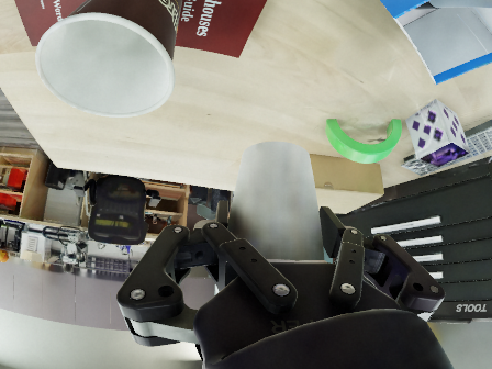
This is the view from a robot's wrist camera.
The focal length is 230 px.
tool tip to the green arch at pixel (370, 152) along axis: 181mm
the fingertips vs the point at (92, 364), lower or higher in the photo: higher
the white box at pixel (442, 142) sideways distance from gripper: right by 289mm
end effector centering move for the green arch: right by 191mm / up by 24mm
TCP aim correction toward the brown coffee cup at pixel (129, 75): left by 112mm / up by 107mm
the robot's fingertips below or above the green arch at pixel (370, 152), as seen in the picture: below
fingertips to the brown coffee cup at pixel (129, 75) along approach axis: 18mm
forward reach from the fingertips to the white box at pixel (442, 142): 113mm
